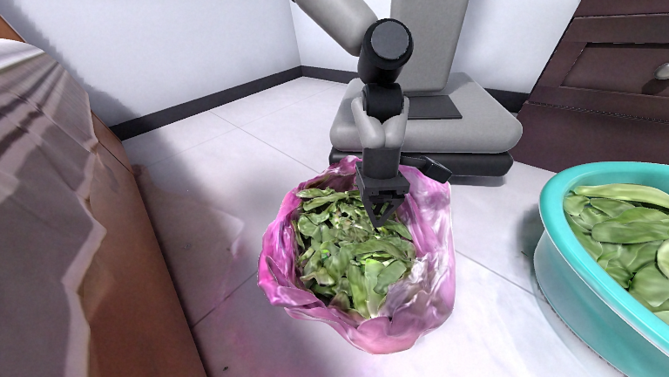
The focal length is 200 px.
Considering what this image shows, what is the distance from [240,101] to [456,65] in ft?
4.32

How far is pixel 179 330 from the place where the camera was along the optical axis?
34.8 cm

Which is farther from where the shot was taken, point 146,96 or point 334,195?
point 146,96

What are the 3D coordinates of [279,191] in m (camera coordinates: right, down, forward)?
(-0.185, 0.010, 0.652)

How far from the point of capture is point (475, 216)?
506 millimetres

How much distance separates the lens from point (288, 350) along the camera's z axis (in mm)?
346

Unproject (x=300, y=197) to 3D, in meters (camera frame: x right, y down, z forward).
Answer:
(-0.076, 0.020, 0.431)

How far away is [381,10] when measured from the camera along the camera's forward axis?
102.5 cm

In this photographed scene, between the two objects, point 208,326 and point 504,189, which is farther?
point 504,189

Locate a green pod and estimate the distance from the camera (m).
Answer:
(617, 193), 0.312 m

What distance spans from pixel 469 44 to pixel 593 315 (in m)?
1.03

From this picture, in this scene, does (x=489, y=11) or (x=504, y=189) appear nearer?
(x=504, y=189)

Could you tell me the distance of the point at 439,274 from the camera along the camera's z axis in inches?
12.92

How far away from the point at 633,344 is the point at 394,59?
458 millimetres

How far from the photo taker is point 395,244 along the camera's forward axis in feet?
1.30

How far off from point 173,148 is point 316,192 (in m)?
0.93

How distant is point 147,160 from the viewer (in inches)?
35.36

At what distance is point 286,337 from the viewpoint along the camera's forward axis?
0.36 meters
